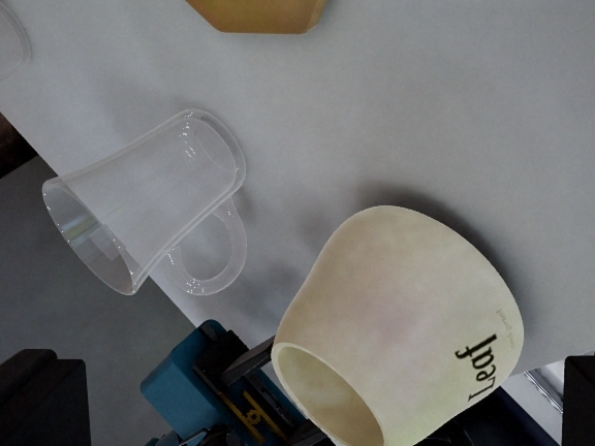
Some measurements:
How do the clear mug at (182,164) and the flower pot at (387,316) compare, which is closer to the camera? Answer: the flower pot
Which sits further from the lens, the spot at (47,407) or the spot at (236,31)? Answer: the spot at (236,31)
What's the range from the camera to the spot at (491,361)? Answer: 13 inches
Checking: how far is the spot at (508,208) from my camera right now? Answer: 12 inches
At what distance from the camera does the spot at (576,73) appear? Answer: 10 inches
Is the spot at (8,104) more remote from the camera than the spot at (37,75)? Answer yes or no. Answer: yes
